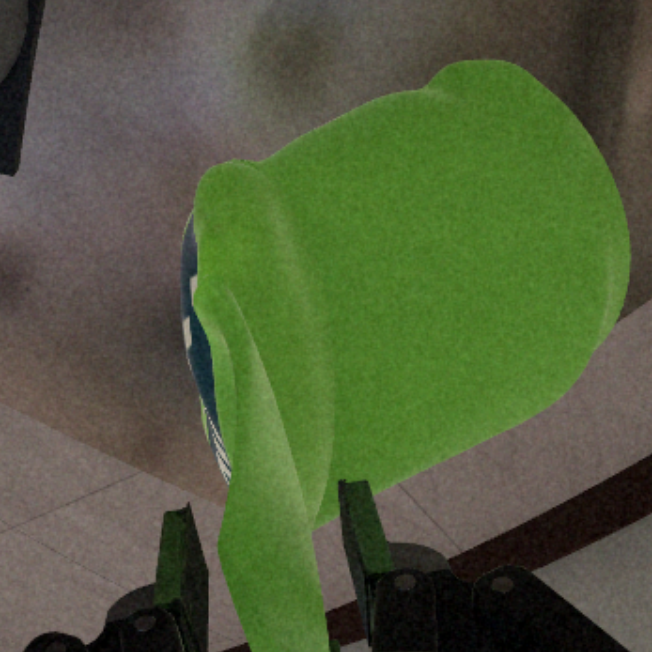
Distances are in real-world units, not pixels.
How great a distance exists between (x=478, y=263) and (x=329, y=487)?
13.1 centimetres

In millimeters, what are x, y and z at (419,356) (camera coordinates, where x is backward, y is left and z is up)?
(-275, -43, -13)

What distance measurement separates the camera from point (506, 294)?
0.297 meters

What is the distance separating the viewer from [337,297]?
9.73 inches

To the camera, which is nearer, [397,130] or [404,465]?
[397,130]

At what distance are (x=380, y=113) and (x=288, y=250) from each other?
0.126 meters

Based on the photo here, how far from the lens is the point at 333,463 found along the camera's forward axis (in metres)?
0.282

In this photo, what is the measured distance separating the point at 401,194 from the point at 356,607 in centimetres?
99.6

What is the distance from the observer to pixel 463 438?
1.093ft

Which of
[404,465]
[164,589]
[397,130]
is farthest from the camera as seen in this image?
[404,465]

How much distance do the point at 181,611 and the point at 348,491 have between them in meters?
0.052

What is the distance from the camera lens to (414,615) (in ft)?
0.339

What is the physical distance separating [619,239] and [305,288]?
277 mm

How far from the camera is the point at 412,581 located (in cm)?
11.1

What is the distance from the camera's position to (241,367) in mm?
147

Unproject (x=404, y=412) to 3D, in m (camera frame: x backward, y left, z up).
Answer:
(-0.285, -0.038, -0.040)

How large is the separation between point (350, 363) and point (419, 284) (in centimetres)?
4.9

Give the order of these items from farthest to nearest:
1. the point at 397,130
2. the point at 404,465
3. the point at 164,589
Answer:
the point at 404,465
the point at 397,130
the point at 164,589

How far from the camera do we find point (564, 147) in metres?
0.364

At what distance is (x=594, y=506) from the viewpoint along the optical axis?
0.829 metres

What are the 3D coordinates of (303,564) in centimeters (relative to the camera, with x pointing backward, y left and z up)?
(-16.6, 0.6, -6.8)

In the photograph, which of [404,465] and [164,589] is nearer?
[164,589]
